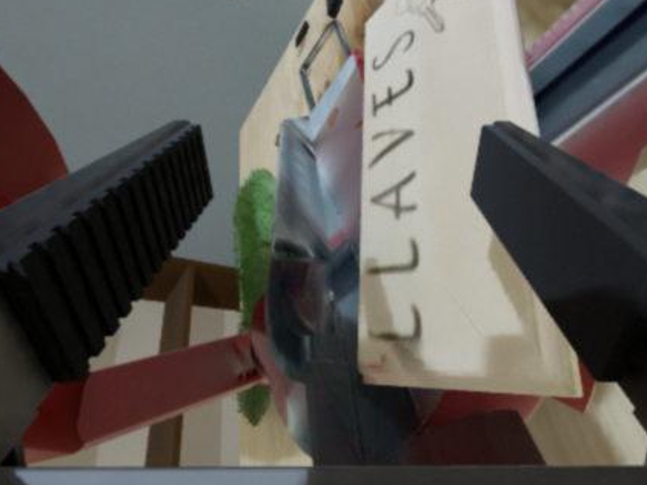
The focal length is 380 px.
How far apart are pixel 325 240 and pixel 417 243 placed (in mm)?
126

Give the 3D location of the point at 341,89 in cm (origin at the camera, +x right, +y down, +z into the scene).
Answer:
(2.2, -15.1, 36.9)

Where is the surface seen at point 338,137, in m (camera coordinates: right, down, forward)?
(0.018, -0.100, 0.354)

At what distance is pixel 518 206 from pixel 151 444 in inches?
75.78

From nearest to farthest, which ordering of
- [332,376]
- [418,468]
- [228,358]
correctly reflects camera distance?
[418,468], [332,376], [228,358]

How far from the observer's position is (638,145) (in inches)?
6.87

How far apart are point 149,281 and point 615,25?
0.21m

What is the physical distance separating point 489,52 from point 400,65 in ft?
0.26

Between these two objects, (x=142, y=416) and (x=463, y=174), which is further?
(x=142, y=416)

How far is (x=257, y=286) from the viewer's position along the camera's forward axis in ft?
1.81

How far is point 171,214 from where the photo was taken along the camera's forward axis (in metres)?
0.08

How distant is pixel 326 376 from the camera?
0.835 ft

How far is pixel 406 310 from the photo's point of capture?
0.21m

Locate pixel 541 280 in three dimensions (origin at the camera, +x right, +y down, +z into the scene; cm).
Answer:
(3.9, 0.6, 6.5)

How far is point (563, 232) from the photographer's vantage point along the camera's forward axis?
0.06 m

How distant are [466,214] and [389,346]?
84 mm

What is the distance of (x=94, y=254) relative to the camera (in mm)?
61

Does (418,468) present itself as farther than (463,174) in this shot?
No

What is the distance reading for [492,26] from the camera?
0.649ft

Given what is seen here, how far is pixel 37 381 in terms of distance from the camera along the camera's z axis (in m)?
0.05

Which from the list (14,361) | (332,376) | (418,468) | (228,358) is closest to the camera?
(418,468)

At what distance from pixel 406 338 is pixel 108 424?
0.814 feet
